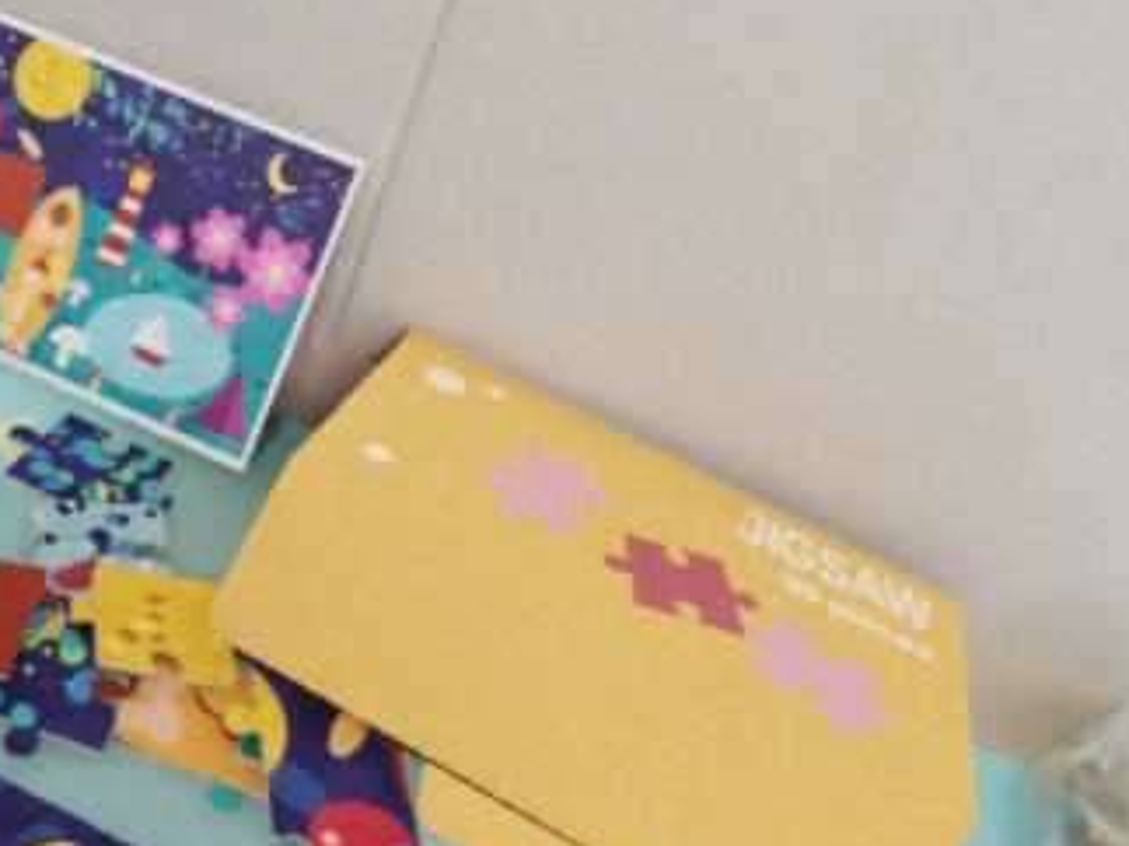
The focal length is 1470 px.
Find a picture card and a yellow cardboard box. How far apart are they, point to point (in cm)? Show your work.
Picture card: at (54, 183), depth: about 55.4 cm
Yellow cardboard box: at (477, 540), depth: about 46.2 cm
Gap in the image plane: about 19.7 cm
Depth gap = 55.4 - 46.2 = 9.2 cm
Distance = sqrt(gap in the image plane^2 + depth gap^2) = sqrt(19.7^2 + 9.2^2) = 21.7 cm
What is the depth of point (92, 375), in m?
0.558
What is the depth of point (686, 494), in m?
0.521
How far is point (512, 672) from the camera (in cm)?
44.7
